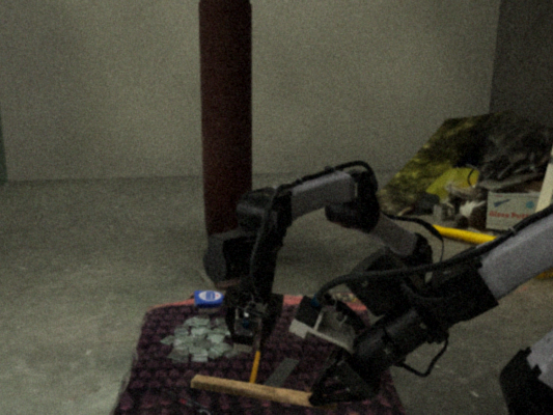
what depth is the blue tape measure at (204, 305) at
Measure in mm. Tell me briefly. Close to 1194 millimeters.
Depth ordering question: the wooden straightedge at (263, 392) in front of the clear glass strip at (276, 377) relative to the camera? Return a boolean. True
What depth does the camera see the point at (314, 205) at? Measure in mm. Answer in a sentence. The depth is 956 millimeters.
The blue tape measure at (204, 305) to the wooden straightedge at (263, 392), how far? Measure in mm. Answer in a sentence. It's about 454 millimeters.
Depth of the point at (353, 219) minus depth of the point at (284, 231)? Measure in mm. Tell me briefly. 159 millimeters more distance.
